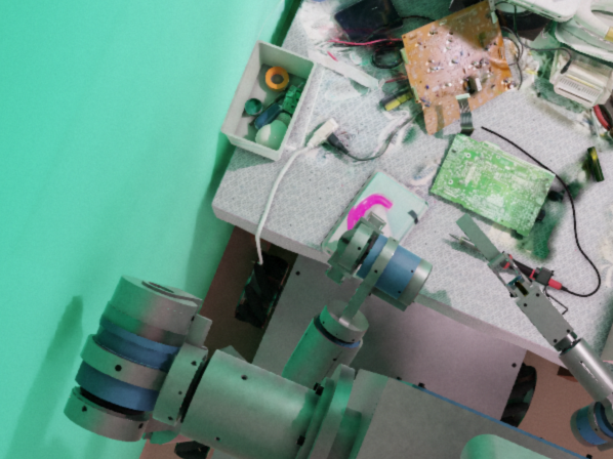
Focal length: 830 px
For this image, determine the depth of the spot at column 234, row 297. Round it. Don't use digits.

two hundred thirteen centimetres

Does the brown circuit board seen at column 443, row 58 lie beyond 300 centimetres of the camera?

nope

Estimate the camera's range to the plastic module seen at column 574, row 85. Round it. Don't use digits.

one hundred forty-one centimetres

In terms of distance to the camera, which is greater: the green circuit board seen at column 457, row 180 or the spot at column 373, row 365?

the spot at column 373, row 365

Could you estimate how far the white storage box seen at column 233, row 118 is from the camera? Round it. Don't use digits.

one hundred thirty-eight centimetres

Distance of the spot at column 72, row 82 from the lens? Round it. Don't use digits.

sixty-three centimetres

